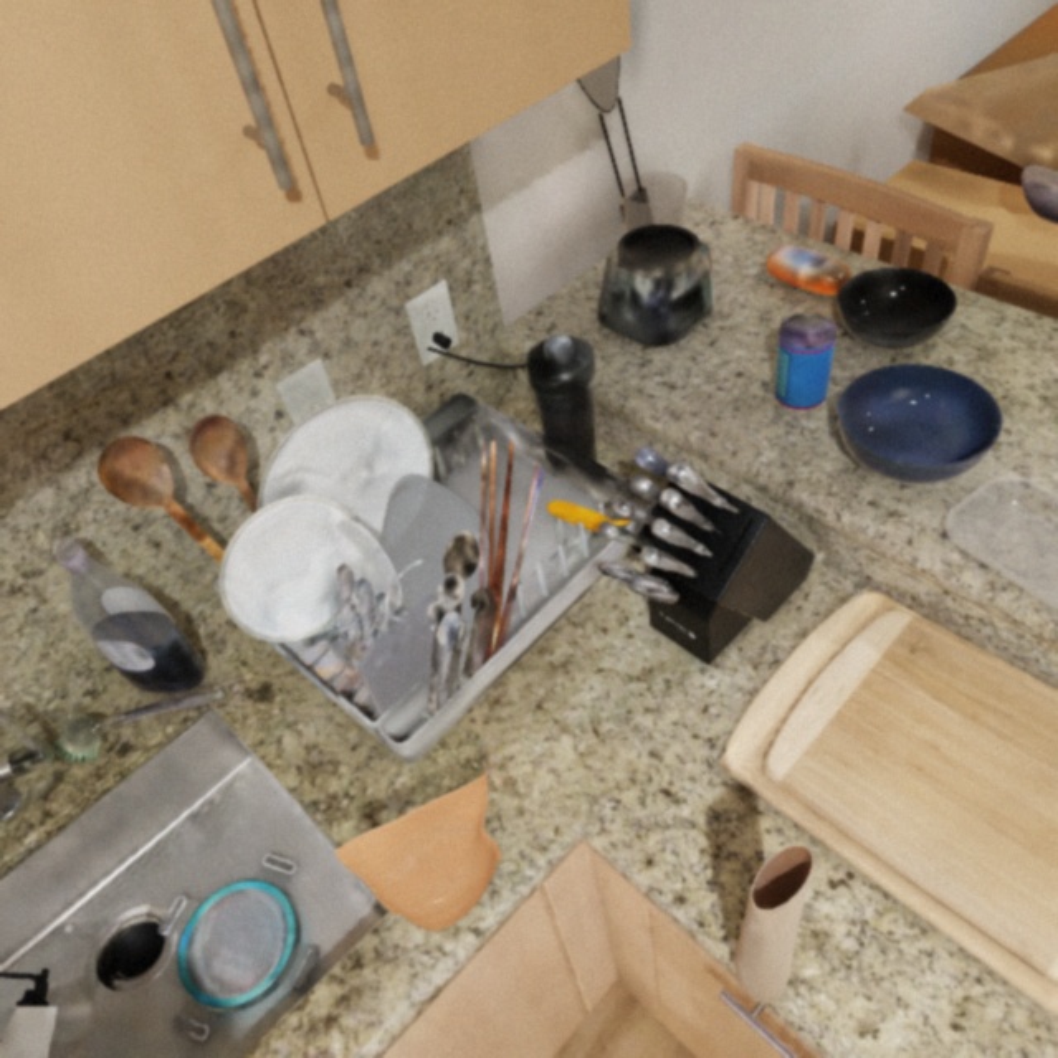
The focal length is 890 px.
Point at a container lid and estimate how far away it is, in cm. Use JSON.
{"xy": [225, 954], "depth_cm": 108.9}
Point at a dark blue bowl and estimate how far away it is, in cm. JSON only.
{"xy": [946, 417], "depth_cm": 114.4}
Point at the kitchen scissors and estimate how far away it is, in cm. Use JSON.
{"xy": [652, 586], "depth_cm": 100.8}
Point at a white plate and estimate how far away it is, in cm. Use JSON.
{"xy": [266, 592], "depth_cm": 110.4}
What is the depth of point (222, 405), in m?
1.12
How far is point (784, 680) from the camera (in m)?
1.05
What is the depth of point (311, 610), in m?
1.15
